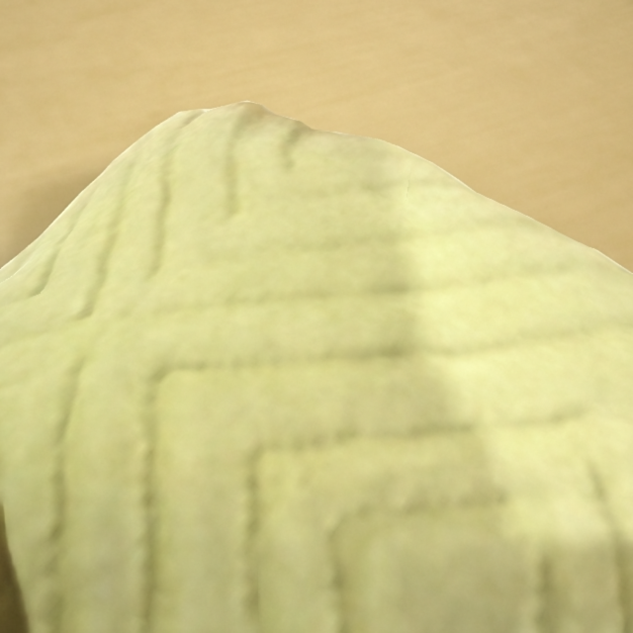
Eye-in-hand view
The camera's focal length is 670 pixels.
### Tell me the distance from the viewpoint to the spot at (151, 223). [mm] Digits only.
103

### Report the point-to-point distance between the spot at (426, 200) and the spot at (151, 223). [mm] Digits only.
42

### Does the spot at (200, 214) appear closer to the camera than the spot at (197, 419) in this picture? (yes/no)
No

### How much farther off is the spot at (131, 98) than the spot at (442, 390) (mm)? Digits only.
117

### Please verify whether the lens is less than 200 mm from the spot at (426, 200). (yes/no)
Yes

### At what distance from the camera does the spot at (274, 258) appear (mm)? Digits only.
93

